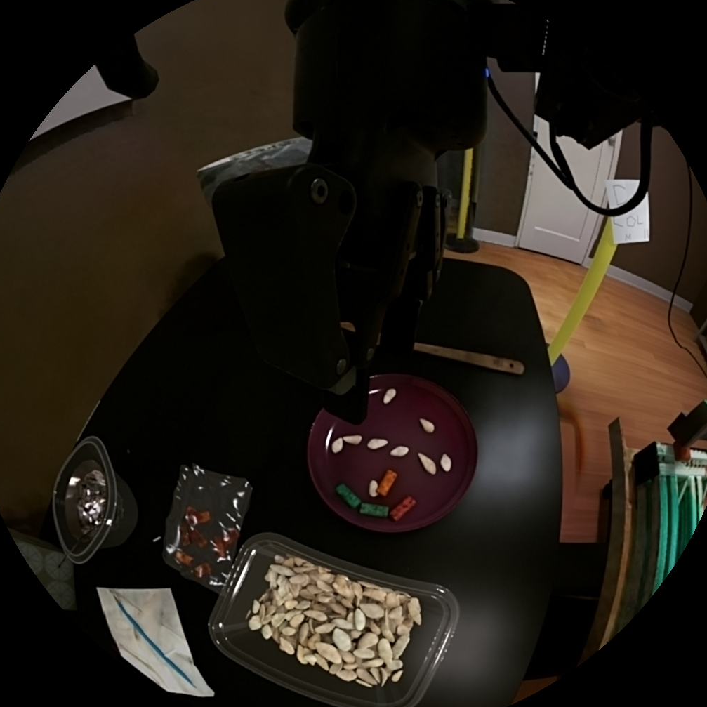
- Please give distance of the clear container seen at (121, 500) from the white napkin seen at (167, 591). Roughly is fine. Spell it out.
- Thirteen centimetres.
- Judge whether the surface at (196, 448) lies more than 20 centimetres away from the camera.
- Yes.
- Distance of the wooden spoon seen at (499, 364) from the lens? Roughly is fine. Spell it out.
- Thirty-four centimetres.
